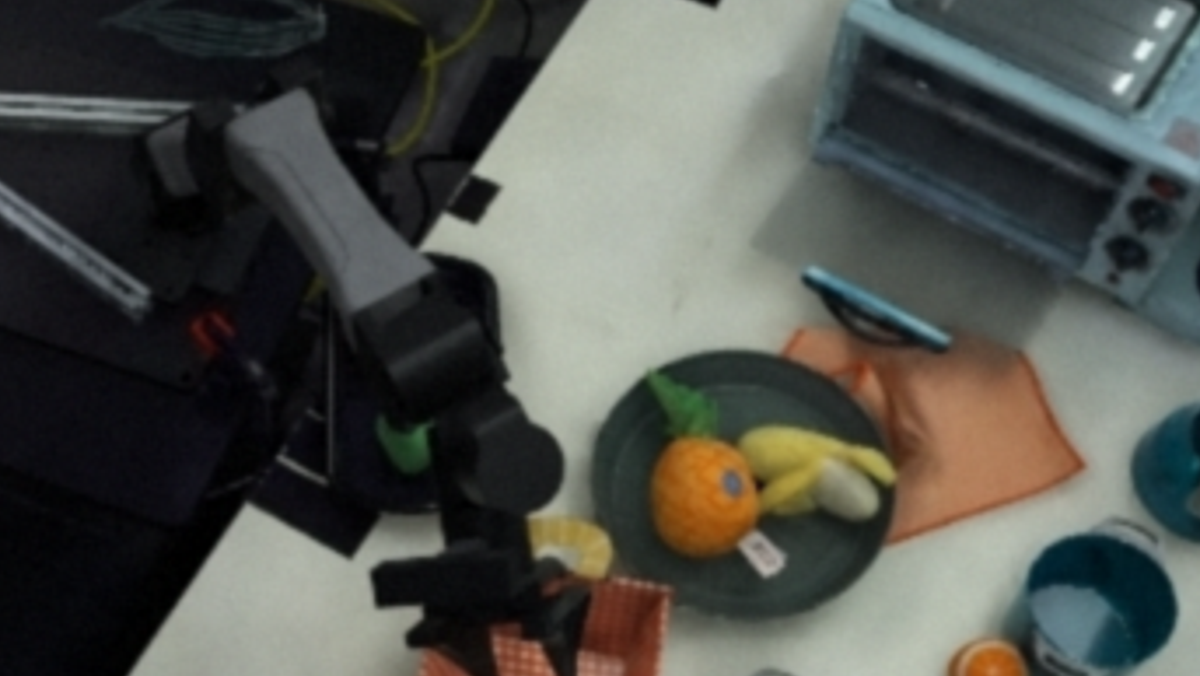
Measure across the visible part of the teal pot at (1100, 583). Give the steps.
Physical size ~ 12.2 cm
Opposite edges: (1039, 553), (1147, 661)
Size in pixels = sqrt((1147 - 1039)**2 + (661 - 553)**2) = 153 px
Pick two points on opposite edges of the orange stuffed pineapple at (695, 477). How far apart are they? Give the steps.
Physical size ~ 7.8 cm
Opposite edges: (651, 496), (741, 458)
Size in pixels = sqrt((741 - 651)**2 + (496 - 458)**2) = 98 px
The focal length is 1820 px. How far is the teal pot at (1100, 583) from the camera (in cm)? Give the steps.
Depth = focal length * physical size / size in pixels = 1820 * 12.2 / 153 = 145.1 cm
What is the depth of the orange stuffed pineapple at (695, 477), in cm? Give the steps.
Depth = focal length * physical size / size in pixels = 1820 * 7.8 / 98 = 144.9 cm
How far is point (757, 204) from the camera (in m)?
1.659
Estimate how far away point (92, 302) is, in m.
1.664
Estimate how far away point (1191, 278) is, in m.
1.555
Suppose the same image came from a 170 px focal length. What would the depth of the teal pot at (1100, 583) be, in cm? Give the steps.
Depth = focal length * physical size / size in pixels = 170 * 12.2 / 153 = 13.6 cm
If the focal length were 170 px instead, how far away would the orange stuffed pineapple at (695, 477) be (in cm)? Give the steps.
Depth = focal length * physical size / size in pixels = 170 * 7.8 / 98 = 13.5 cm
